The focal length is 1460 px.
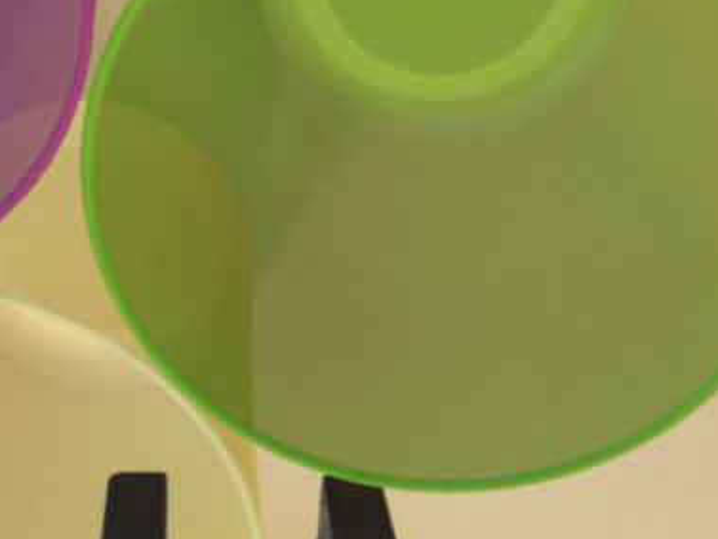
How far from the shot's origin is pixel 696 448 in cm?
26.2

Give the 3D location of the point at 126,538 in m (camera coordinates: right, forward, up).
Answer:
(-0.027, 0.167, -0.031)

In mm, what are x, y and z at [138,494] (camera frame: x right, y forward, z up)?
(-26, 174, -27)

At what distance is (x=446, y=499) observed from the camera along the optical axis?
0.888ft

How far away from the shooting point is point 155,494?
0.17m

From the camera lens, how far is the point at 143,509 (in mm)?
171

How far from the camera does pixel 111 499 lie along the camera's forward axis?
0.565ft

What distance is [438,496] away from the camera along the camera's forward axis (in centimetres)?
27.0

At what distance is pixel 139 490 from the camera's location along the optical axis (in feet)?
0.57

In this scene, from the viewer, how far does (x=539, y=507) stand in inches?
10.63

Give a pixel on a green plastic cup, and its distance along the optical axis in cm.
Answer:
[355,315], 19.1 cm
